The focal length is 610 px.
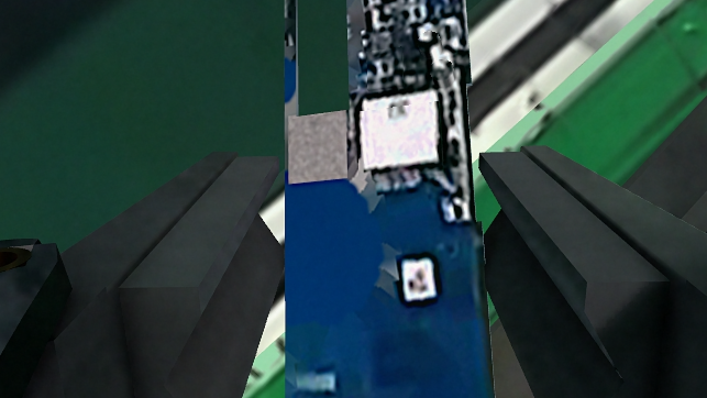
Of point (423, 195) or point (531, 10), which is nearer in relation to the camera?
point (423, 195)

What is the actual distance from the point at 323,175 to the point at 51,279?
7.3 cm

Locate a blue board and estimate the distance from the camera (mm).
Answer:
[405,362], 105 mm

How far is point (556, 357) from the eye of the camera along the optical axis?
0.071 metres

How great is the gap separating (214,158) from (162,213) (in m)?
0.030

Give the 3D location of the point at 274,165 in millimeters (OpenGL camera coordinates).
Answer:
(-14, 6, -104)

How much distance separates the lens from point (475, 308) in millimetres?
104

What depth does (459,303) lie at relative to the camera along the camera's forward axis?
0.104 m

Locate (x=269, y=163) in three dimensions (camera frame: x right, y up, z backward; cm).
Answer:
(-1.4, 0.6, -10.4)

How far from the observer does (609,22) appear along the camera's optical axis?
200 mm

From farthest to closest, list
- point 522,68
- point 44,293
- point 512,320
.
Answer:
point 522,68 → point 512,320 → point 44,293

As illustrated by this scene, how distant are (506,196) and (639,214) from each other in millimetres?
20

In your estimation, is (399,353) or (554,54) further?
(554,54)

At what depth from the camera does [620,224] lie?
67 mm

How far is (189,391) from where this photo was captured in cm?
6.3

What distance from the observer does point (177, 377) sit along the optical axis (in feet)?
0.204

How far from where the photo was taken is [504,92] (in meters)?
0.196
